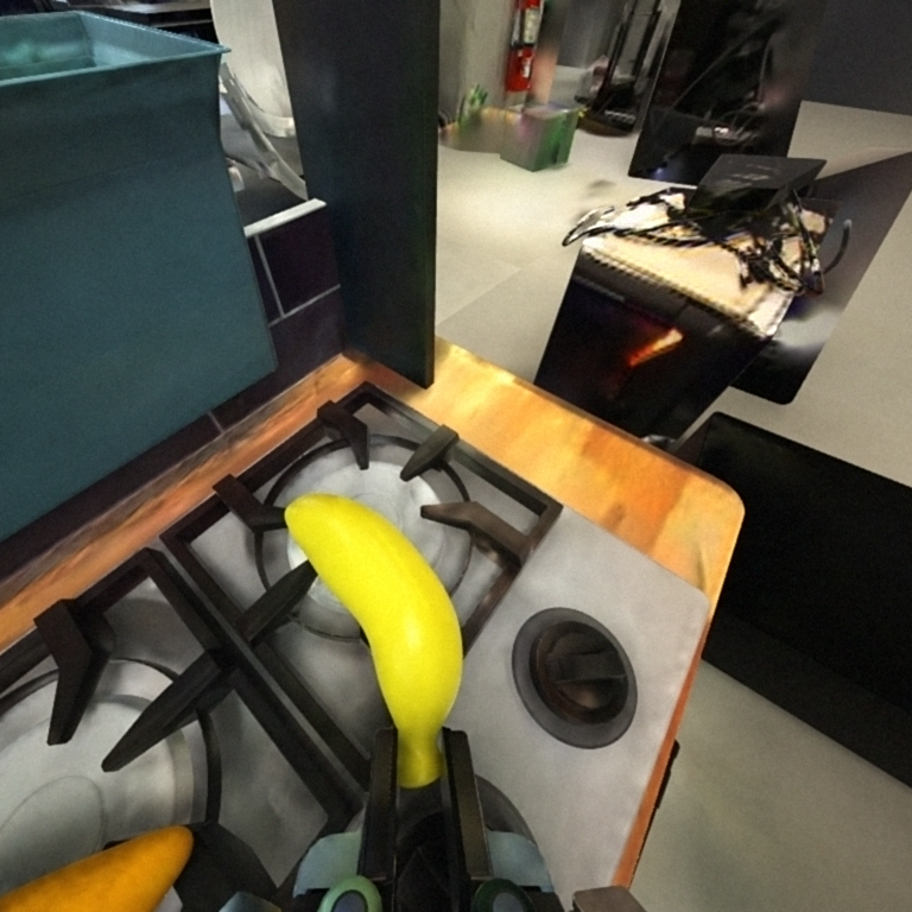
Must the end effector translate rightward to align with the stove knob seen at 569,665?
yep

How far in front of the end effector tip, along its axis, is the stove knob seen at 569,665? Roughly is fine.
2 cm forward.

